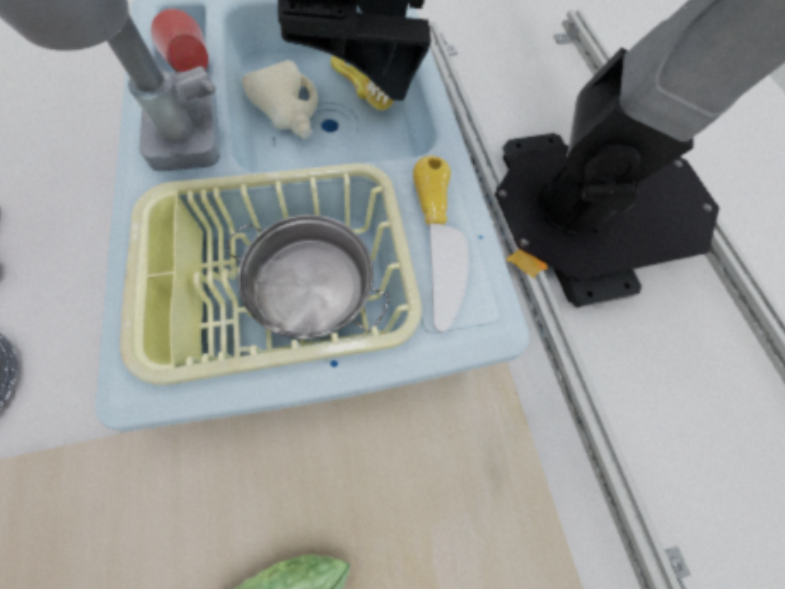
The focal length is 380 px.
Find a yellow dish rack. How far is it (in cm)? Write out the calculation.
Position in the image: (166, 320)
Endpoints: (123, 291), (407, 244)
Span in pixels = sqrt((407 - 123)**2 + (291 - 244)**2) = 288 px
Actual span ~ 18.5 cm
Depth = focal length * actual span / span in pixels = 380 * 18.5 / 288 = 24.4 cm
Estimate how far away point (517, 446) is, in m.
0.305
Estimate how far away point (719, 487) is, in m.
0.314
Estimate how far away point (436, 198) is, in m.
0.268
